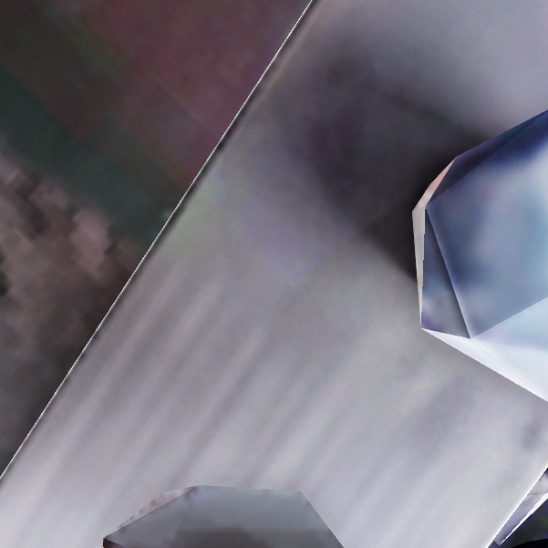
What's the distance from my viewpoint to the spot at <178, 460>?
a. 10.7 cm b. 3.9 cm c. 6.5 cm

a.

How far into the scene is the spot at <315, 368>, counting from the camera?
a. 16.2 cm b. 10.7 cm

b.

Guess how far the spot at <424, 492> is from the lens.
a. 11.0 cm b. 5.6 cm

a.

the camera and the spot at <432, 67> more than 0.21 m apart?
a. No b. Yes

a.

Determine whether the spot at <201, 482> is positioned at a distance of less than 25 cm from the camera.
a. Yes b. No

a.

